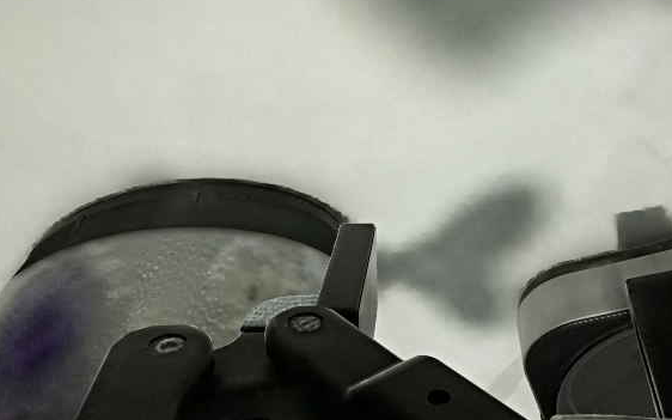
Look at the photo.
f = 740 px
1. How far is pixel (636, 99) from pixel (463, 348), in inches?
8.0
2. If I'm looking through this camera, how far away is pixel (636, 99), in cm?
33.3
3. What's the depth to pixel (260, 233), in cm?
35.2
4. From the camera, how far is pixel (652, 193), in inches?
14.5
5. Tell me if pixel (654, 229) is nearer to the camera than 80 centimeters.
yes
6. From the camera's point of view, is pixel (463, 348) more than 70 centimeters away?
no
